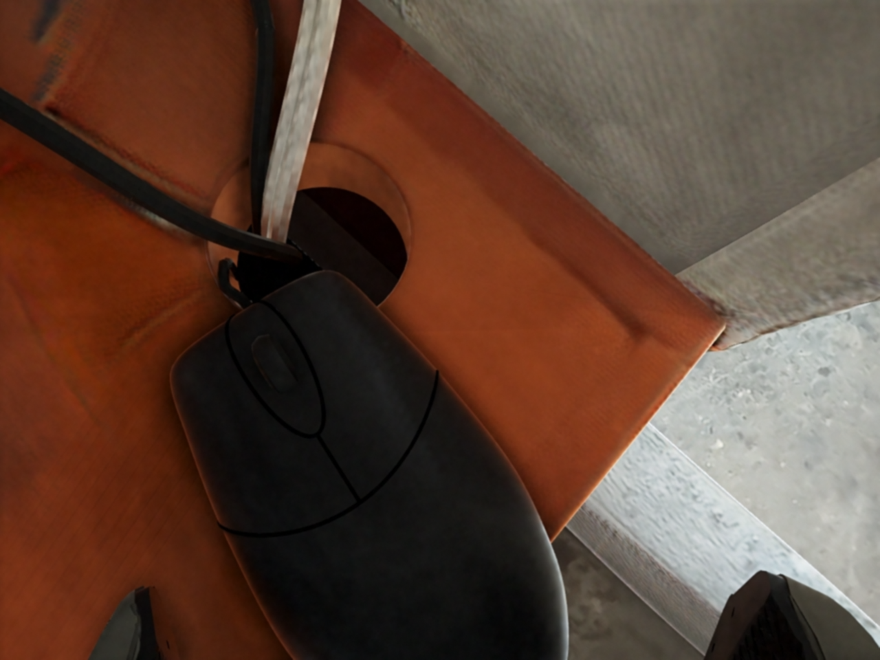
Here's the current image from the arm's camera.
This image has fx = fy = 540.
Query: quick check: the black mouse at pixel (302, 383) left or right of the tool tip
Result: Left!
Query: How far am I from the black strip at pixel (225, 267), measured at the fingertips? Answer in centimeters.
Result: 8.7cm away.
Query: Along the approach direction, how far must the gripper still advance to reach the black mouse at pixel (302, 383)? Answer in centimeters.
Result: 1.3cm forward.
